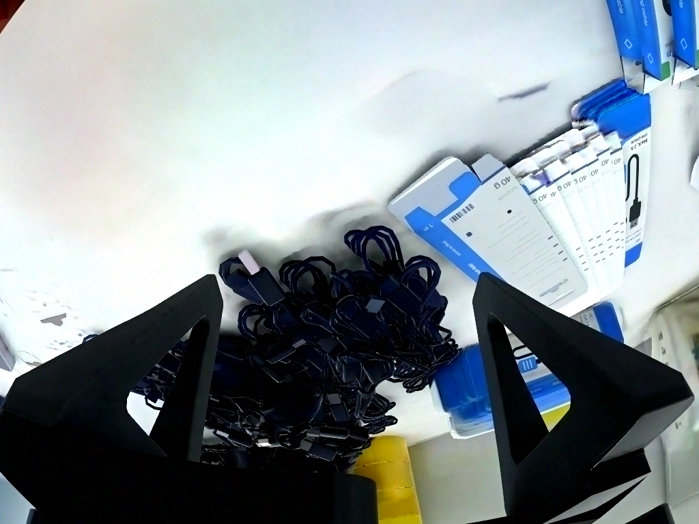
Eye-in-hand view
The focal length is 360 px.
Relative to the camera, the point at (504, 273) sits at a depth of 297 mm.
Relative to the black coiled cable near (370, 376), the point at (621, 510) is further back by 100 mm.
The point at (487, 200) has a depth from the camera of 239 mm.
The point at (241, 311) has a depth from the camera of 289 mm.
